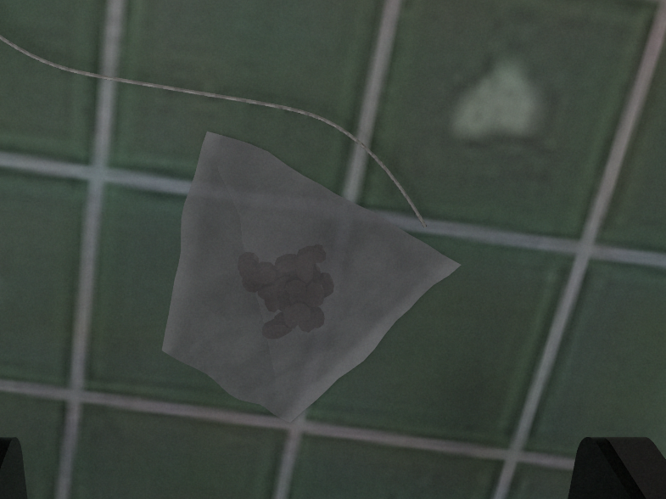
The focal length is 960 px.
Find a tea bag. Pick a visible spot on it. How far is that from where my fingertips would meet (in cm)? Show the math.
Where the fingertips would meet: at (298, 497), depth: about 11.9 cm
Tea bag: at (258, 294), depth: about 17.7 cm
Forward = object depth - fingertip depth = 17.7 - 11.9 = 5.8 cm
Right of the fingertips: about -0.3 cm
Down from the fingertips: about -2.6 cm
Distance = sqrt(forward^2 + right^2 + down^2) = sqrt(5.8^2 + (-0.3)^2 + (-2.6)^2) = 6.4 cm
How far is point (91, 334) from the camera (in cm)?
20.0
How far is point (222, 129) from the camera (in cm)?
18.1
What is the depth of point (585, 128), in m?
0.18
